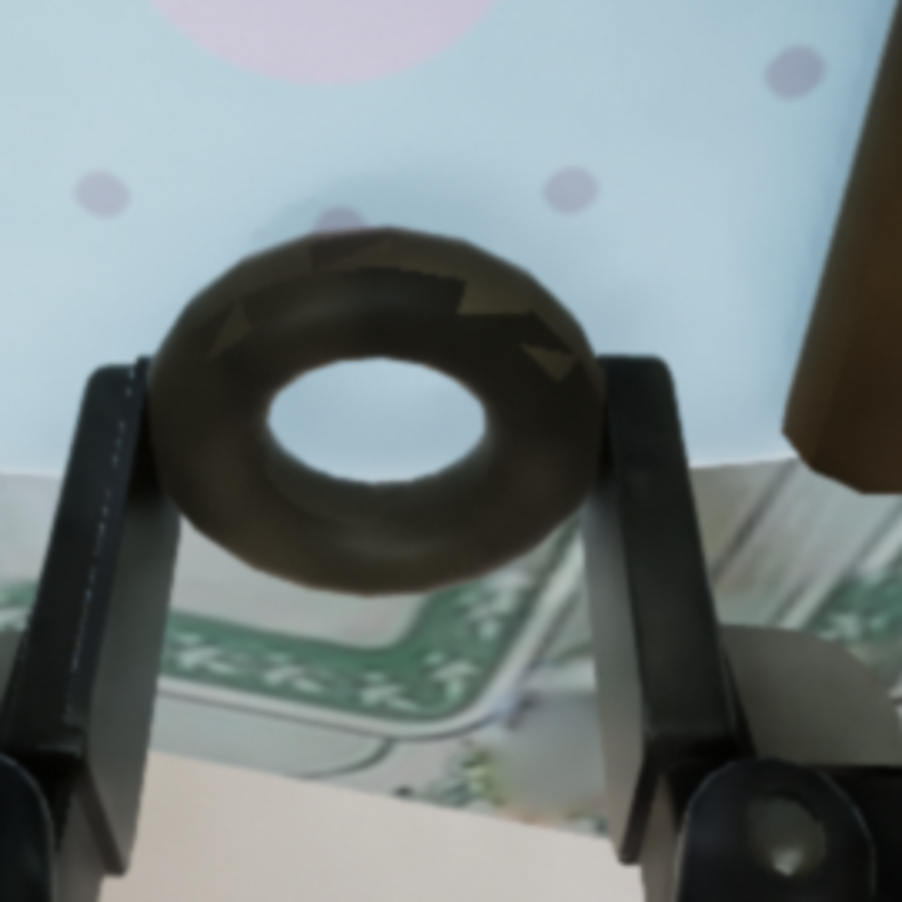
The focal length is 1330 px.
I'd like to know the width of the dark ring.

The real width of the dark ring is roughly 4 cm.

what is distance of the dark ring to the camera

From where the picture was taken, the dark ring is about 11 cm away.

